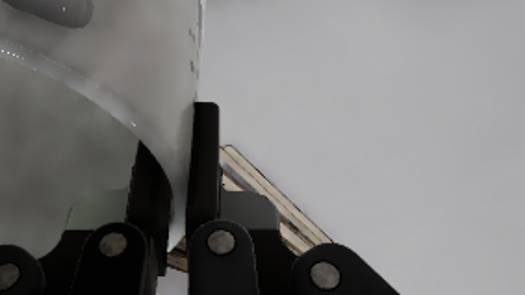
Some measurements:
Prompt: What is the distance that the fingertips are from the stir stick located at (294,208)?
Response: ~20.2 cm.

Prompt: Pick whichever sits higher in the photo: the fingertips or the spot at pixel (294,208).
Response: The fingertips.

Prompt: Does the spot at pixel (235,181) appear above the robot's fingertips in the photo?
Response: No.

